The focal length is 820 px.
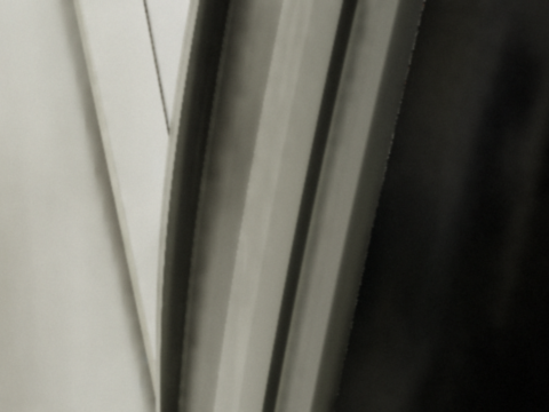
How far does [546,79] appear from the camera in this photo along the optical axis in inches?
5.16

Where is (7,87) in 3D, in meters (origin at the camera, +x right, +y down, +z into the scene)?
(-0.191, -0.085, 0.584)

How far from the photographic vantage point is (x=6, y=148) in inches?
23.19

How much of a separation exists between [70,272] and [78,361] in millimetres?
71

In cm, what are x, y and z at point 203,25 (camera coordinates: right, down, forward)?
(-3.7, -9.3, 42.3)

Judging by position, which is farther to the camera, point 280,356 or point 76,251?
point 76,251

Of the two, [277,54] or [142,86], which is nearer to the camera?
[277,54]

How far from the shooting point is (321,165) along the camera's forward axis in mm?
131

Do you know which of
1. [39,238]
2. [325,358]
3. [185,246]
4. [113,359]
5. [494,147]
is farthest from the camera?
[113,359]

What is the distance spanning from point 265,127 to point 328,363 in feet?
0.250

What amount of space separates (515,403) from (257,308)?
0.050 metres

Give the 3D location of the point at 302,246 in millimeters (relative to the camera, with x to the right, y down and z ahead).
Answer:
(5, 7, 135)

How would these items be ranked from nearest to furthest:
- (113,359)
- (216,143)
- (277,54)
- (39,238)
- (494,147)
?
1. (494,147)
2. (277,54)
3. (216,143)
4. (39,238)
5. (113,359)

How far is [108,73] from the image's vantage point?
2.000 ft

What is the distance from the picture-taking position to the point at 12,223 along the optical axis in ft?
1.964

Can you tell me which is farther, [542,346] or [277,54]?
[277,54]

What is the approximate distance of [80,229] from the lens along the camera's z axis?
0.628 metres

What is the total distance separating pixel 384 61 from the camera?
0.107 meters

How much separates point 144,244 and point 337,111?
0.532 meters

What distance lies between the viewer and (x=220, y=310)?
342 millimetres

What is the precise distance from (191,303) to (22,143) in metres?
0.232

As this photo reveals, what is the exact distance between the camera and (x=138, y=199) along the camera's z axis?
637 mm
